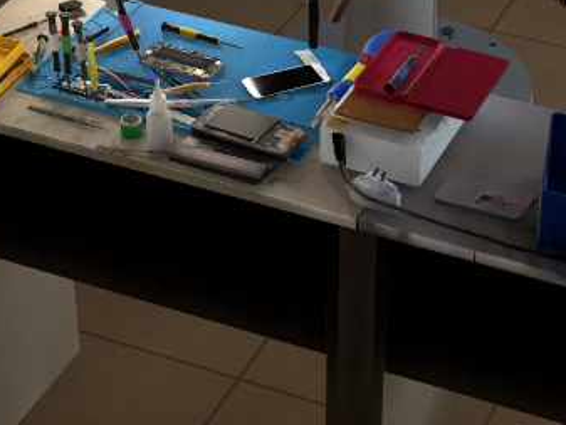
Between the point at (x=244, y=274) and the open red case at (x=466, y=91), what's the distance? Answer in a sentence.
They're about 0.41 meters apart.

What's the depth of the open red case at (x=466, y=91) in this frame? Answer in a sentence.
It's 2.59 meters away.

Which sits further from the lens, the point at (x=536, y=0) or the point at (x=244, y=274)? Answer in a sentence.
I'd go with the point at (x=536, y=0).

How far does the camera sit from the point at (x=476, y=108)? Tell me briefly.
Roughly 2.56 meters.

